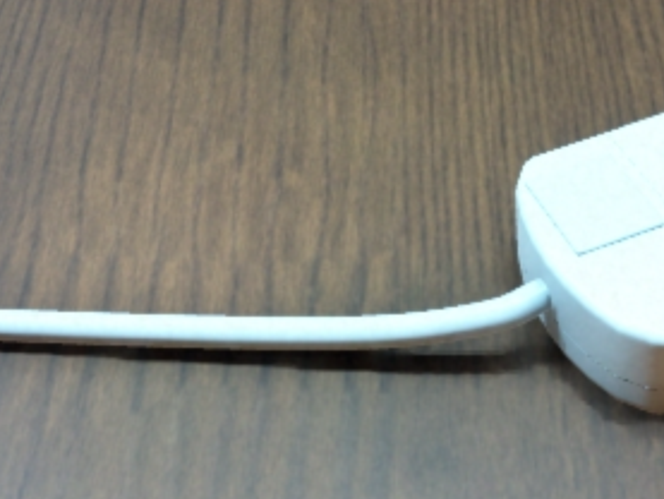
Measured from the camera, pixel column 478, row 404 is 11.7 inches away.
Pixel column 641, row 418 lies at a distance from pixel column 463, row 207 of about 3.0 inches.
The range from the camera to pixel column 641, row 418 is 11.4 inches.
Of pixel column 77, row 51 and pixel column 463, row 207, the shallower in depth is pixel column 463, row 207.
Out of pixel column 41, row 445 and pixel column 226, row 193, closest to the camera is pixel column 41, row 445.
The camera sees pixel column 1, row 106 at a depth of 15.5 inches.
